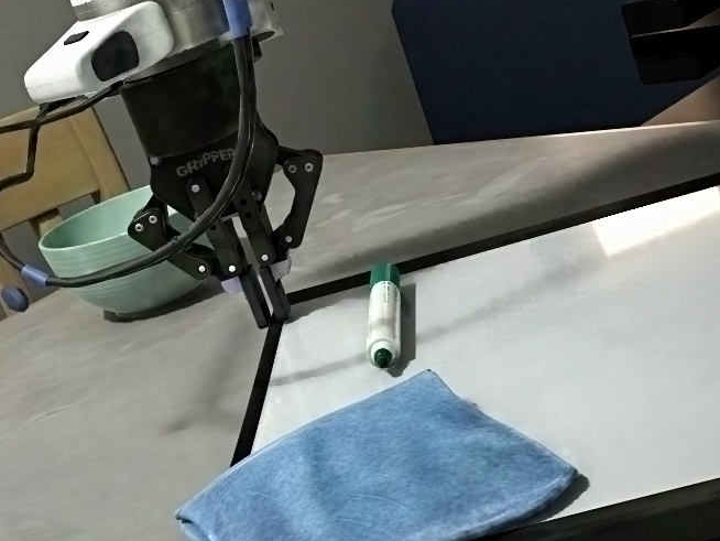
Prompt: How much distance separates the camera from the blue cloth at <421, 485> in cm? Say it as you would aloud.
Response: Sixty-nine centimetres.

Prompt: How much distance separates the camera from the marker at <389, 356> in cm? Say it as you would aloud.
Response: Eighty-eight centimetres.

Prompt: How much distance separates the camera from the surface at <274, 540> in cm? Say it as you would aloud.
Response: Sixty-nine centimetres.

Prompt: How much distance separates the camera from the surface at <404, 359> in cm? Say it as you would aloud.
Response: Ninety centimetres.

Prompt: How much distance separates the camera from the surface at <258, 163> in cm? Say it as you would aloud.
Response: Ninety-nine centimetres.

Prompt: How much distance separates the camera from the surface at <471, 172> in cm? Say it as you would aloud.
Response: One hundred thirty-four centimetres.

Prompt: What's nearer the camera in this picture, the surface at <159, 490> or the surface at <362, 507>?
Response: The surface at <362, 507>.

Prompt: The surface at <483, 179> — depth in cm? Say it as you would aloud.
Response: One hundred thirty-one centimetres.

